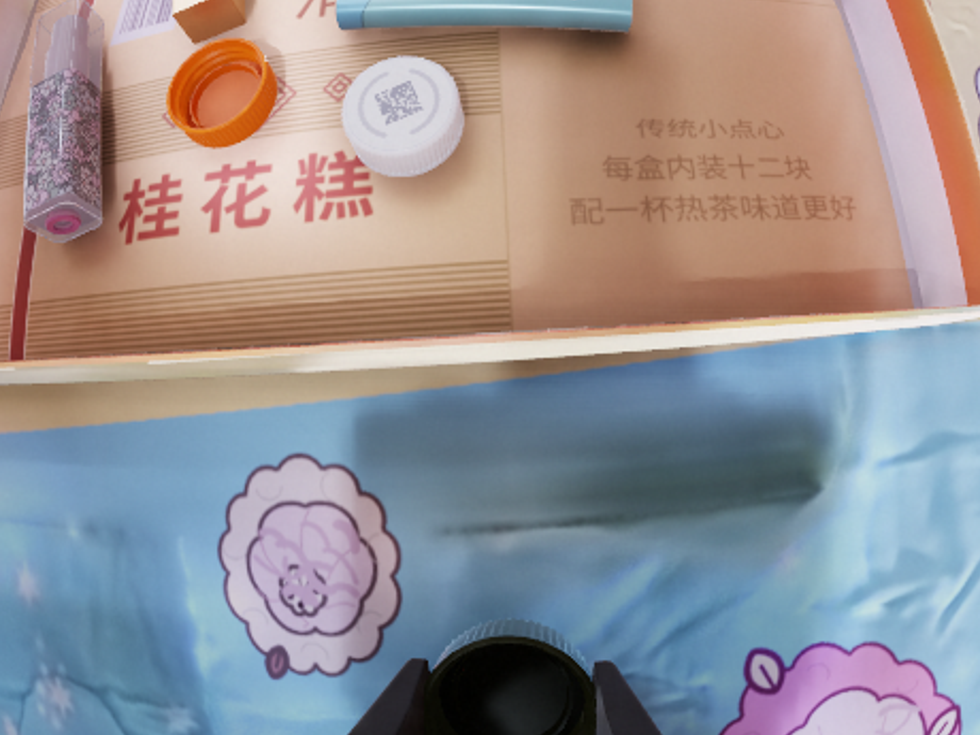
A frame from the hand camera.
In the plane at right angles to the fingers, the tool must move to align with the white bottle cap at 401,107 by 28 mm left and 94 mm up.
According to the wrist camera, the floral lip balm tube sits relative to the claw's center line at 97 mm up.
The approach-axis offset between the TCP and the white bottle cap at 401,107 is 83 mm.
Aiming the tool tip at the orange bottle cap at 207,94 without moving forward requires 90 mm left and 103 mm up.
Along the camera's viewing axis, the floral lip balm tube is 141 mm out.
